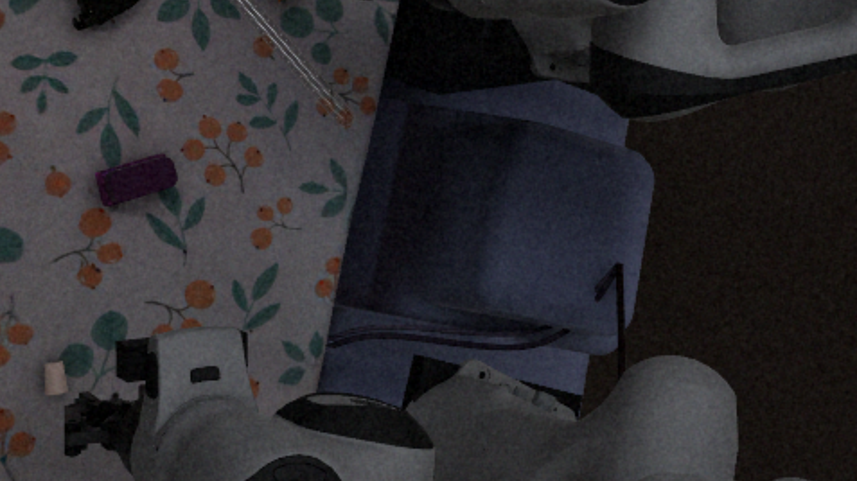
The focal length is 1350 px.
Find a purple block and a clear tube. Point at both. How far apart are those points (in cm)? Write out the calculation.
Purple block: pixel (128, 189), depth ≈ 121.2 cm
Clear tube: pixel (265, 20), depth ≈ 131.6 cm
Difference across the image ≈ 18.8 cm
Depth difference = 131.6 - 121.2 = 10.4 cm
Distance = sqrt(difference across the image^2 + depth difference^2) = sqrt(18.8^2 + 10.4^2) = 21.5 cm
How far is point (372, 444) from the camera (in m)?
0.89
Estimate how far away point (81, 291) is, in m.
1.22
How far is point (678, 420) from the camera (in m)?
1.07
